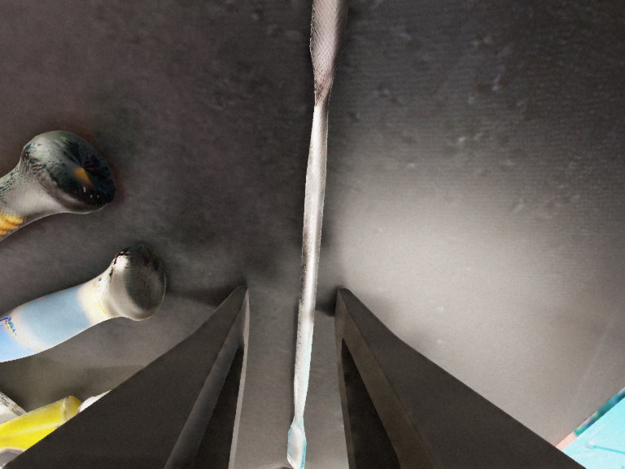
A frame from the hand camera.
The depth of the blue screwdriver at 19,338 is 10.1 cm.
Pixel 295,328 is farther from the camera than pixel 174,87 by 3.9 cm.
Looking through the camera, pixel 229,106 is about 8.8 cm away.
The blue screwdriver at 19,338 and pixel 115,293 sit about 3.8 cm from each other.
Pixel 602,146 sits 9.8 cm from the camera.
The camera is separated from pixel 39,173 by 7.5 cm.
